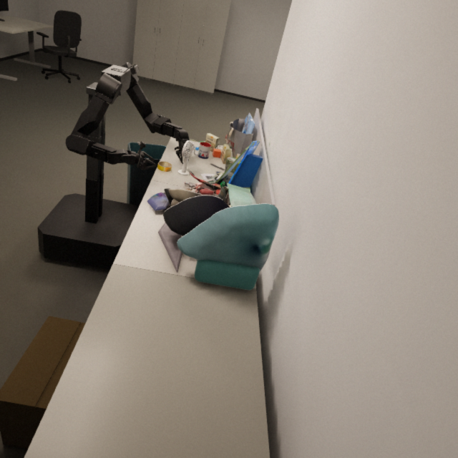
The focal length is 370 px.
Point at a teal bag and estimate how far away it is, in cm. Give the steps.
Pixel: (240, 254)
Edges: (186, 234), (270, 249)
Size in the image = √((270 - 186)² + (249 - 234)²) = 85 px
Physical size ≈ 33.3 cm
Distance = focal length × physical size / size in the image = 370 × 33.3 / 85 = 145.0 cm
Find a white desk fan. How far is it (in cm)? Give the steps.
Pixel: (190, 147)
Edges: (182, 175), (189, 141)
Size in the image = √((189 - 182)² + (175 - 141)²) = 35 px
Physical size ≈ 21.9 cm
Distance = focal length × physical size / size in the image = 370 × 21.9 / 35 = 231.5 cm
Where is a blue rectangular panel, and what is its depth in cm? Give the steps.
Pixel: (248, 165)
Edges: (241, 160), (257, 169)
Size in the image = √((257 - 241)² + (169 - 160)²) = 18 px
Physical size ≈ 11.5 cm
Distance = focal length × physical size / size in the image = 370 × 11.5 / 18 = 236.4 cm
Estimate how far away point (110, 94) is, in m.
2.02
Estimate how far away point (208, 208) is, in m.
1.53
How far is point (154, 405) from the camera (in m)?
1.01
